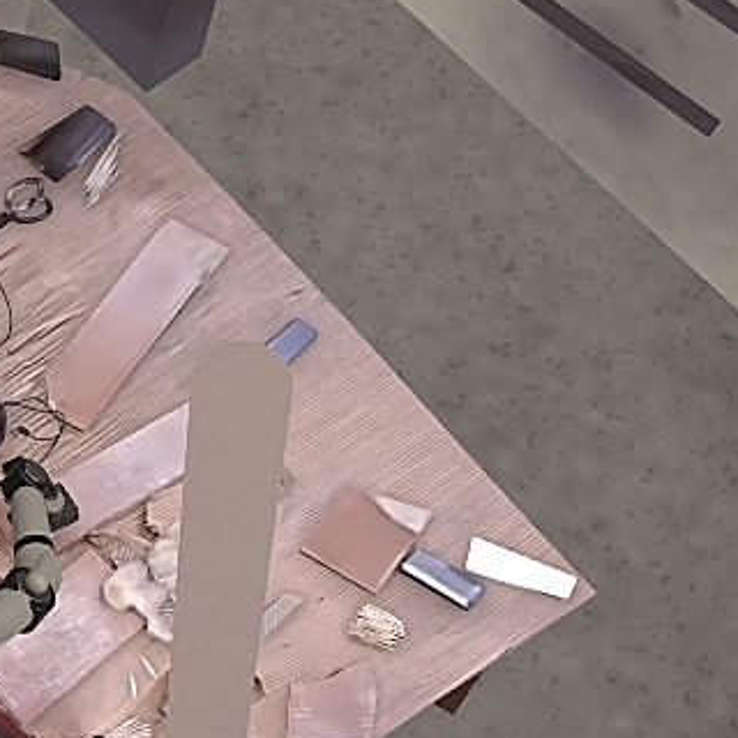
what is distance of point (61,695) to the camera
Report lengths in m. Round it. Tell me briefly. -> I'd estimate 4.1 m.
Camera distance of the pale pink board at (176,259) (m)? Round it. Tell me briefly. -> 4.5 m from the camera.
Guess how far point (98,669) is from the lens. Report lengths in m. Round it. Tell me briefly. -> Close to 4.2 m.
